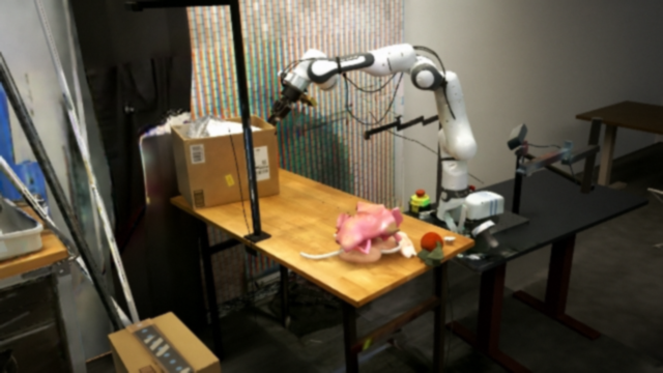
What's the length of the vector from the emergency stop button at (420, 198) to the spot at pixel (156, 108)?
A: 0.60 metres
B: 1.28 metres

B

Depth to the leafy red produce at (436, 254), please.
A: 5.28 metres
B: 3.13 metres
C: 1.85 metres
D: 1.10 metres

C

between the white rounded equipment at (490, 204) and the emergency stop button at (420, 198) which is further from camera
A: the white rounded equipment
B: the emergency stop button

B

